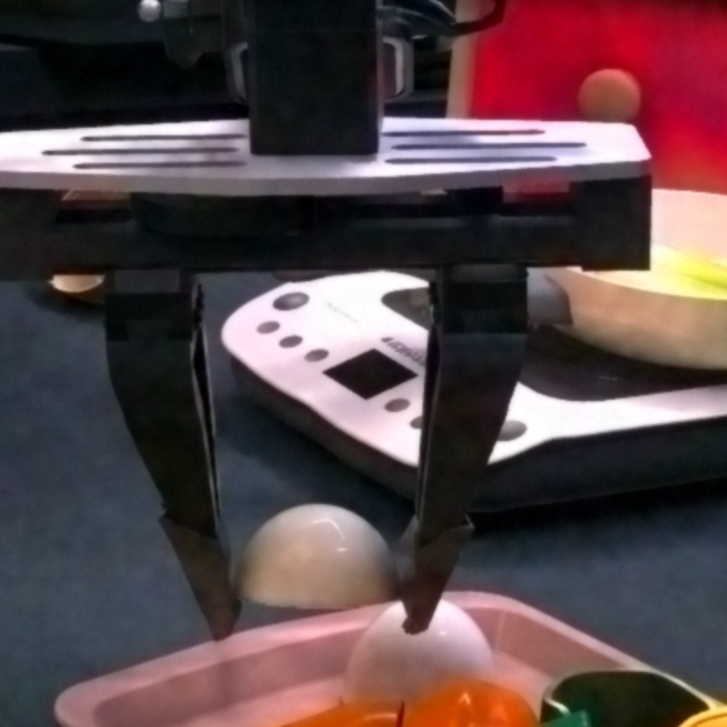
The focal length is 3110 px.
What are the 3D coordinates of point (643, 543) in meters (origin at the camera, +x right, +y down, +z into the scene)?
(0.082, 0.053, 0.913)

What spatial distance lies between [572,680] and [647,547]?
5.70 inches

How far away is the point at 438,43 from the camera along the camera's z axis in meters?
0.806

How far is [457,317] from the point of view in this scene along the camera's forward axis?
27.53 inches

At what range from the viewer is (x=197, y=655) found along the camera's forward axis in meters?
0.785

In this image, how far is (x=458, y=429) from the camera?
27.78 inches

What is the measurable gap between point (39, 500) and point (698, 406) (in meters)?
0.198

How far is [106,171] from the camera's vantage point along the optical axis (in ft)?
2.247

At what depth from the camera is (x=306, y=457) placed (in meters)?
0.959

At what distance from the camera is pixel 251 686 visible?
786mm

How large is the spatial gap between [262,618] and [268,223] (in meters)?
0.187

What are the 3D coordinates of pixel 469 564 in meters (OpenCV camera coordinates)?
(0.030, 0.058, 0.887)

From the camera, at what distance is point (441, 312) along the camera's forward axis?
0.702m

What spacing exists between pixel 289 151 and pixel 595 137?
73mm

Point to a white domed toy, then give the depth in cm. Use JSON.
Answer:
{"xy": [285, 570], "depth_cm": 71.8}
